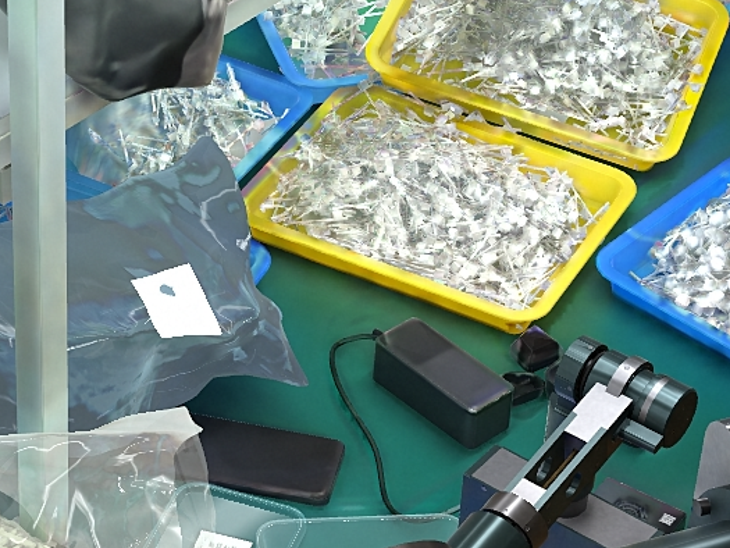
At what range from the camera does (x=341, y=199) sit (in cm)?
273.6

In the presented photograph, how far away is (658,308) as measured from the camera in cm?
263.4

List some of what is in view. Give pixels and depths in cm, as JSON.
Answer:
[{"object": "black phone", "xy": [245, 447], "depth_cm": 249.1}]

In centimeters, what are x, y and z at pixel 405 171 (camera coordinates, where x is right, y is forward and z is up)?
(3.8, 273.5, 9.6)

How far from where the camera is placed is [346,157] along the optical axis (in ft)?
9.14

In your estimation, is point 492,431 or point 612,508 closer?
point 612,508

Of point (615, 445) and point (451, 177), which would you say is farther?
point (451, 177)

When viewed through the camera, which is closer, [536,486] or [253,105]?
[536,486]

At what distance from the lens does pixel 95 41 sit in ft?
7.03

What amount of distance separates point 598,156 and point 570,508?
779mm

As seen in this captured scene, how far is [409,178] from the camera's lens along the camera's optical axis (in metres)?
2.74

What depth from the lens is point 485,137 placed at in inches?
111.43

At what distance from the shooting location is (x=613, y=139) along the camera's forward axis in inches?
110.55

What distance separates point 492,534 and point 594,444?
4.28 inches

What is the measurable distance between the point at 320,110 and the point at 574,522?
0.82 metres

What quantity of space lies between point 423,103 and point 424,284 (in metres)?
0.28

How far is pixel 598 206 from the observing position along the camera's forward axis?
2.80 meters

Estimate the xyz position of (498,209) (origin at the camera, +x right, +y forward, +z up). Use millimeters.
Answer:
(124, 2709, 60)
